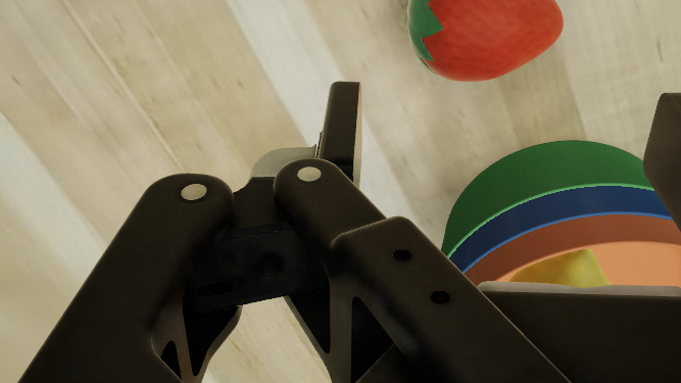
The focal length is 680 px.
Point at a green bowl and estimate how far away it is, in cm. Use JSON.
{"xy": [552, 161], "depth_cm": 25.0}
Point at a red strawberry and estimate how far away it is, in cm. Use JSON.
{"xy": [508, 18], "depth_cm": 20.3}
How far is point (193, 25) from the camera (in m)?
0.25
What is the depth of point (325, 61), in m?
0.26
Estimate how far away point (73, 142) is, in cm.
27.5
